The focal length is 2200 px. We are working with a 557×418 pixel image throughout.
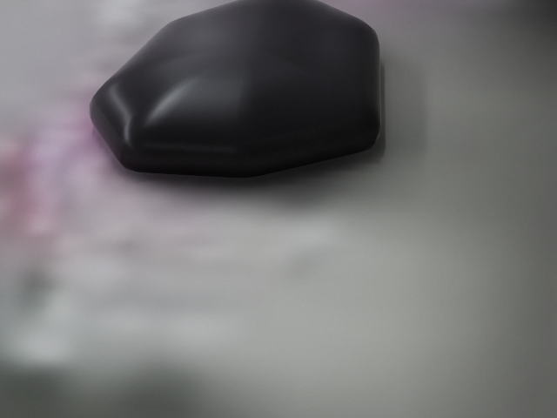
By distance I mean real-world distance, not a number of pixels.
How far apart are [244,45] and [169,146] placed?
51 millimetres

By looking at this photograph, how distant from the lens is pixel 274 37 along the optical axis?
721 millimetres

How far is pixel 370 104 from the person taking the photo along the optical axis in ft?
2.31

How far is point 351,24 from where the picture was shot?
736 mm

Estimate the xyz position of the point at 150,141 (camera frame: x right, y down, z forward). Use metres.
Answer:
(-0.040, -0.021, 0.686)

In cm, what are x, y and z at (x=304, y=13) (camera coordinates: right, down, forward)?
(0.9, -6.6, 73.7)

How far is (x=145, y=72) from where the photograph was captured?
2.315 ft

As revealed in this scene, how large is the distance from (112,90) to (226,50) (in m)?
0.04

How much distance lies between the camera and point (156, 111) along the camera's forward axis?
69.0 centimetres

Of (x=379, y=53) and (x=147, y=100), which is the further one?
(x=379, y=53)

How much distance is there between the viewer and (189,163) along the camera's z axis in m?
0.69

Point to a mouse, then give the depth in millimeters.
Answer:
(273, 75), 702 millimeters

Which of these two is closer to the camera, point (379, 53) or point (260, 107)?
point (260, 107)

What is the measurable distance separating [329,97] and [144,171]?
63 mm

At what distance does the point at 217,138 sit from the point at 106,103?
0.04 meters

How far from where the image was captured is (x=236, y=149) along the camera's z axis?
68.4 cm

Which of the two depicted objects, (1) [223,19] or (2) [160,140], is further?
(1) [223,19]

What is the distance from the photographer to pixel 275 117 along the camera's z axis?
690 millimetres
